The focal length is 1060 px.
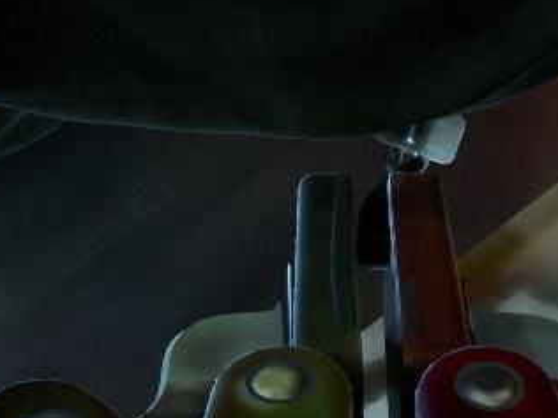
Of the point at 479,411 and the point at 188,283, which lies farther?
the point at 188,283

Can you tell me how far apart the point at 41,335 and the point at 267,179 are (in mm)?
92

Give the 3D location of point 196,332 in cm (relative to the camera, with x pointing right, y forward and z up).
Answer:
(-0.8, 10.5, -1.2)

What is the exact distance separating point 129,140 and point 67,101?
0.642ft

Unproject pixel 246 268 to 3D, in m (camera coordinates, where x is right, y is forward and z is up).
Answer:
(-0.011, 0.369, -0.021)

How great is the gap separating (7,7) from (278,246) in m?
0.23

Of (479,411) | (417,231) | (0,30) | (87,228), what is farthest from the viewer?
(87,228)

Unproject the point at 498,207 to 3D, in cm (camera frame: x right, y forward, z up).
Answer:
(8.1, 38.4, 0.1)

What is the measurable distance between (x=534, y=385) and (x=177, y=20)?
2.78 inches

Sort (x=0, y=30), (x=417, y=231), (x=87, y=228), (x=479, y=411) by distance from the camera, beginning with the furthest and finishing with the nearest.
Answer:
(x=87, y=228) → (x=0, y=30) → (x=417, y=231) → (x=479, y=411)

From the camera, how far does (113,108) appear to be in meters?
0.15

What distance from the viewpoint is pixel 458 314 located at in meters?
0.10

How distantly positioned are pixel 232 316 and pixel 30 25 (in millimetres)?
63

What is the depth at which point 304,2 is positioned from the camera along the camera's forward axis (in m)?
0.12

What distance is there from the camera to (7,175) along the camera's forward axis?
1.132 ft

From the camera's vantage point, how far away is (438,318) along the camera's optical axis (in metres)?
0.10

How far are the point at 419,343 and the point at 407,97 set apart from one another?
4.3cm

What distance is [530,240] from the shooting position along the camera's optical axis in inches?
16.48

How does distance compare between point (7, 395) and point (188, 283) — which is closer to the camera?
point (7, 395)

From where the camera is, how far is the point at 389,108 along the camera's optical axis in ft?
0.44

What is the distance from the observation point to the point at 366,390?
40.1 cm

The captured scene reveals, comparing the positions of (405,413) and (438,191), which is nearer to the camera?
(405,413)

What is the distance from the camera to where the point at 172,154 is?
0.35 metres
